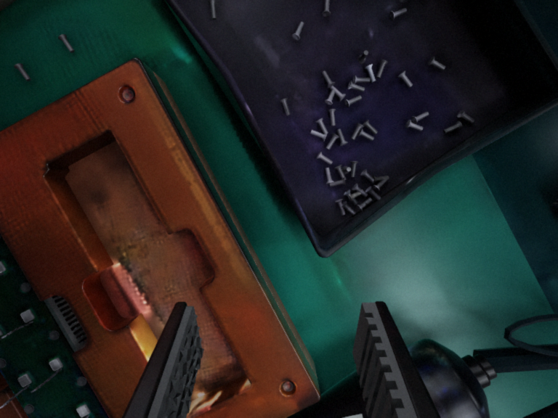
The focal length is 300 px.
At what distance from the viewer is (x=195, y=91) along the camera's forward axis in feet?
0.661

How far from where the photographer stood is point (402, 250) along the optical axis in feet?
0.685

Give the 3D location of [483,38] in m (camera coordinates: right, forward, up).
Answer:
(0.133, 0.195, 0.111)

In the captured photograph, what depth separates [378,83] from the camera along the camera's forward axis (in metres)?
0.198

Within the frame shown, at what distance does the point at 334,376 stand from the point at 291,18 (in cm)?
24.7

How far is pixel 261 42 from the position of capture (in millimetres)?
196

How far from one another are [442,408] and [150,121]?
221mm

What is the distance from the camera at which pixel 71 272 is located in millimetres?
173

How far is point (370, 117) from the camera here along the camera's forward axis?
0.200 m

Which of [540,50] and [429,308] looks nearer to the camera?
[540,50]

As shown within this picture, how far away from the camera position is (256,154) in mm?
204

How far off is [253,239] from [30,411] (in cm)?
16.7

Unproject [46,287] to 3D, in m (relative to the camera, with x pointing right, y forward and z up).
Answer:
(-0.135, 0.174, -0.045)

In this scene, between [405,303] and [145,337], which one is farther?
[405,303]

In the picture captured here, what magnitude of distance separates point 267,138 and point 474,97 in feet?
0.457

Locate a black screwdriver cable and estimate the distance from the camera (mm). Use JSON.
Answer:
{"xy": [548, 359], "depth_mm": 176}

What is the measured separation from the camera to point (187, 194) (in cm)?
17.0

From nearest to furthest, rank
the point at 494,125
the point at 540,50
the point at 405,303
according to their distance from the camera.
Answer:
the point at 540,50 < the point at 494,125 < the point at 405,303

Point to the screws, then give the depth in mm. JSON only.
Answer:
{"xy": [343, 170], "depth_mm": 200}
